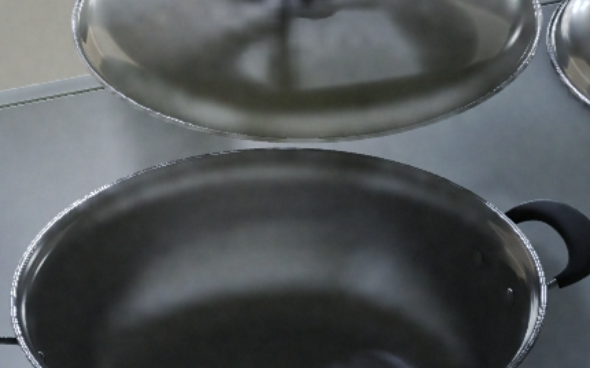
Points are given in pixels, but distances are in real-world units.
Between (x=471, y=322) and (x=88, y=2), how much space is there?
0.883ft

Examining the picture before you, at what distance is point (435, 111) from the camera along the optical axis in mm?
1654

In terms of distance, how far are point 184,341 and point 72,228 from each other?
0.282 ft

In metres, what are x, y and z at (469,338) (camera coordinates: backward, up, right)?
(-1.646, -0.076, 0.087)

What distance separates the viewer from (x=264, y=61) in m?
1.66

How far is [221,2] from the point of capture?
1.69 m

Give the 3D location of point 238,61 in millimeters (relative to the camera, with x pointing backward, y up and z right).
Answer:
(-1657, 61, -28)

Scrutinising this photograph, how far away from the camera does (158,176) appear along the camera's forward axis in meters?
1.67

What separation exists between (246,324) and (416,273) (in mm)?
90

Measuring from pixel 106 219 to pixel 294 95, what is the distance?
113 millimetres

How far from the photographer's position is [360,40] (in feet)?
5.46

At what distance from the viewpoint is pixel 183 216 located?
1684 millimetres

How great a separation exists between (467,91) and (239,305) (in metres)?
0.16

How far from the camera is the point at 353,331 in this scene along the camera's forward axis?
167.8 centimetres

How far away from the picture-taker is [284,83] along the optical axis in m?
1.65

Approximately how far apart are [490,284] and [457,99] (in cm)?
9.6

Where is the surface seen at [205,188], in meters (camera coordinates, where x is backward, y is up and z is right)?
(-1.683, -0.002, -0.046)

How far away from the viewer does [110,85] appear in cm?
168.3
